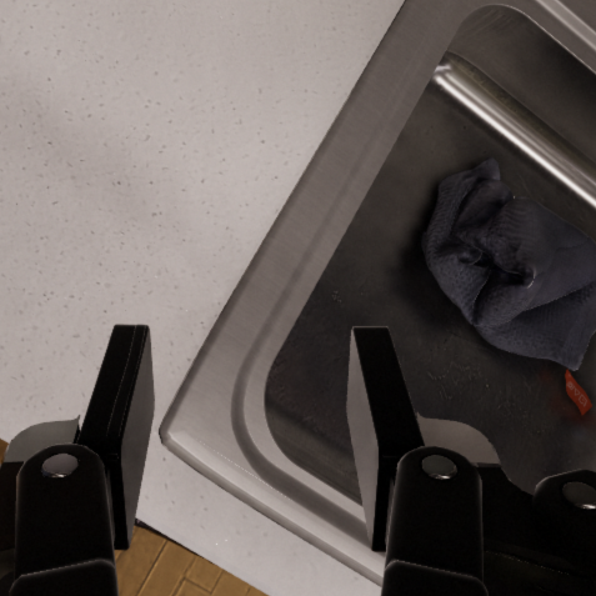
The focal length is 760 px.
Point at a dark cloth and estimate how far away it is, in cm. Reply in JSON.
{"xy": [476, 238], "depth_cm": 69.5}
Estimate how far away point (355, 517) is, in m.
0.525
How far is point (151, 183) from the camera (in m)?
0.511
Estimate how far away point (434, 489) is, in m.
0.105
